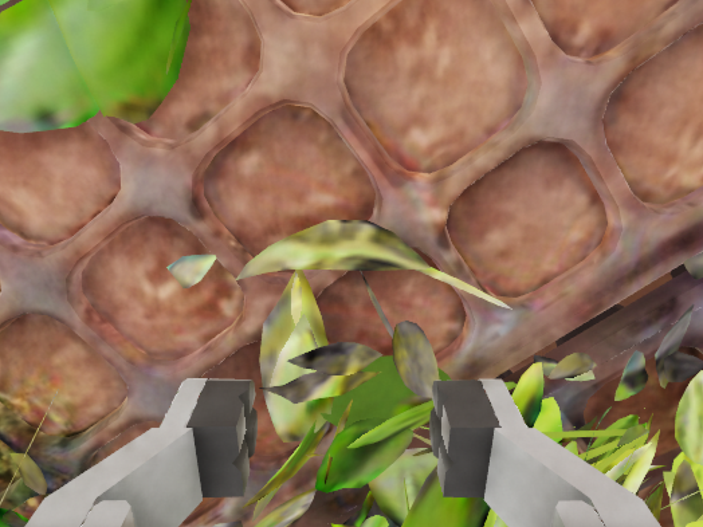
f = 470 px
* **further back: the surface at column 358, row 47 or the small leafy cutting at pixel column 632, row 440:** the small leafy cutting at pixel column 632, row 440
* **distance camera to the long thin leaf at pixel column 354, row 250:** 11 cm
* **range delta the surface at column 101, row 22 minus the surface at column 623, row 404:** -5 cm
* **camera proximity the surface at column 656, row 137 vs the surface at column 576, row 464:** the surface at column 576, row 464
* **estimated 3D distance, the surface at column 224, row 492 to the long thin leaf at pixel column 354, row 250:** 6 cm
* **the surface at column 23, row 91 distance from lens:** 9 cm
